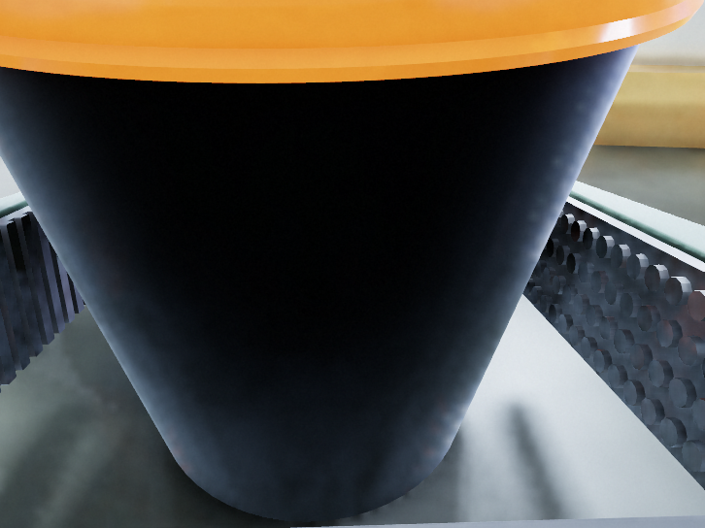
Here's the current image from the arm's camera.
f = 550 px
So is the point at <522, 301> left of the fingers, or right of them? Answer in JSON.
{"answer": "right"}
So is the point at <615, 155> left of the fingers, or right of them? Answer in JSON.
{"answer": "right"}
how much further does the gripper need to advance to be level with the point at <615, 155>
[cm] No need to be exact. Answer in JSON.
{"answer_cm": 10}
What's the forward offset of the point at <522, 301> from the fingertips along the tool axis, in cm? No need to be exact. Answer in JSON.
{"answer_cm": 1}
